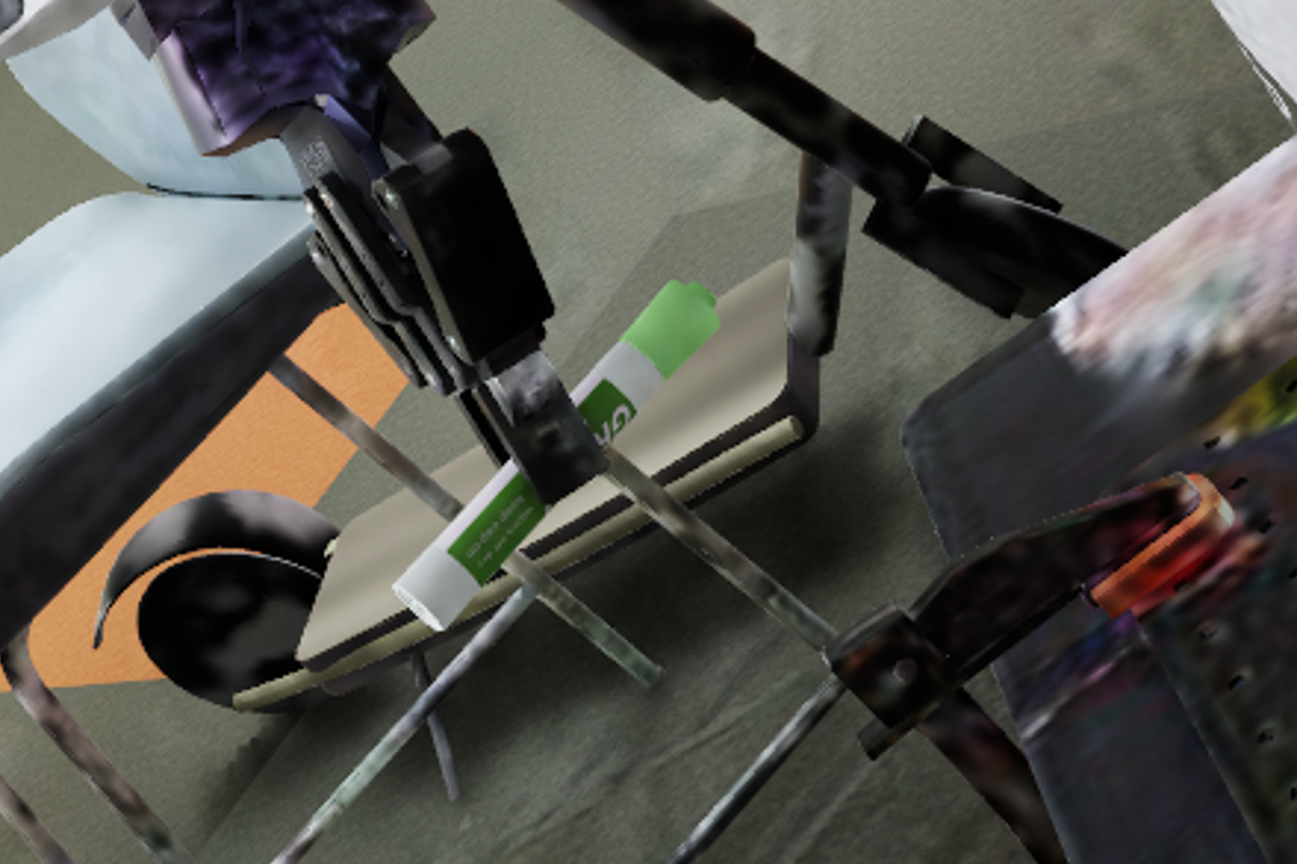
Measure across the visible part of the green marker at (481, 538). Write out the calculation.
Physical span ≈ 4.7 cm
Endpoints: (413, 612), (530, 486)
Apparent span = sqrt((530 - 413)^2 + (612 - 486)^2) = 172 px
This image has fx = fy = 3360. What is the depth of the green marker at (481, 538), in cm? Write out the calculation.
Distance = focal length * physical span / apparent span = 3360 * 4.7 / 172 = 91.8 cm
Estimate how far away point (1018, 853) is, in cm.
221.0
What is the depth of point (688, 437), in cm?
268.0
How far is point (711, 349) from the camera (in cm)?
276.9
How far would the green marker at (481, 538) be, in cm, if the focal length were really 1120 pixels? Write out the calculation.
Distance = focal length * physical span / apparent span = 1120 * 4.7 / 172 = 30.6 cm
